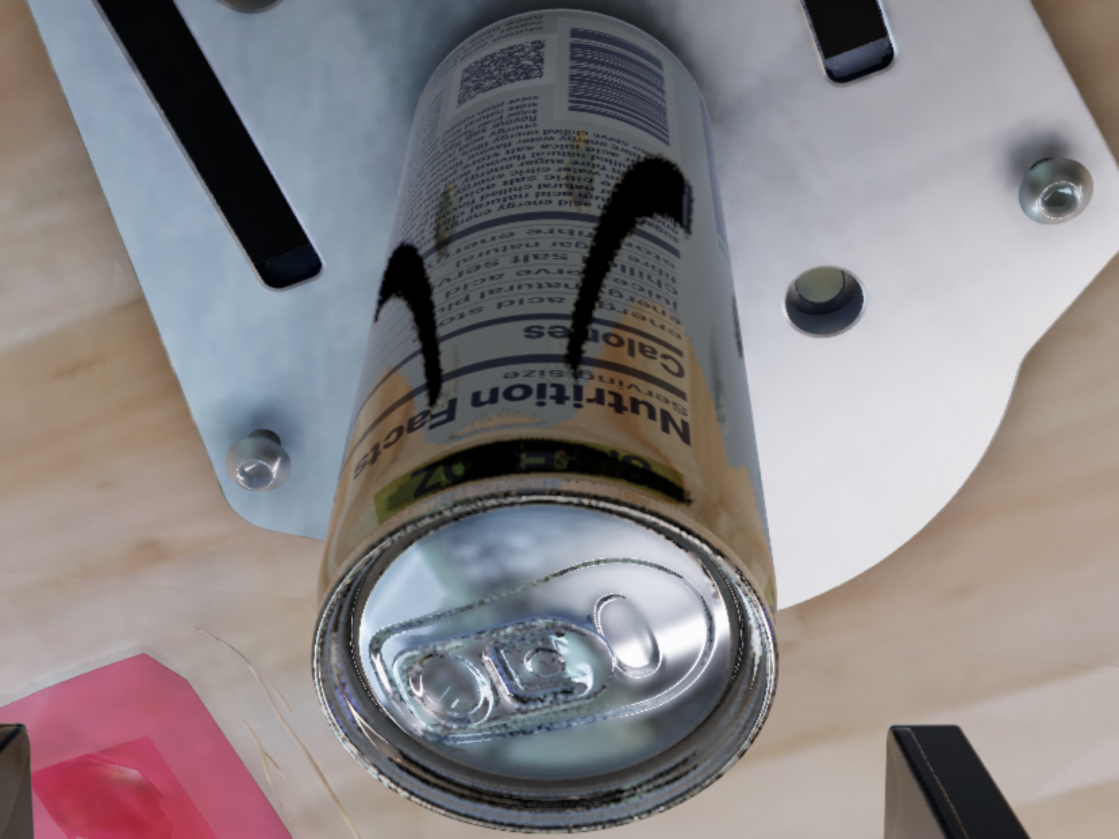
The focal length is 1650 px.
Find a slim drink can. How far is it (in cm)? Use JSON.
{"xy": [568, 503], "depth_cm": 17.4}
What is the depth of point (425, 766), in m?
0.194
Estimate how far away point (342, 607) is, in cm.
18.0
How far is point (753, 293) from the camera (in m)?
0.312
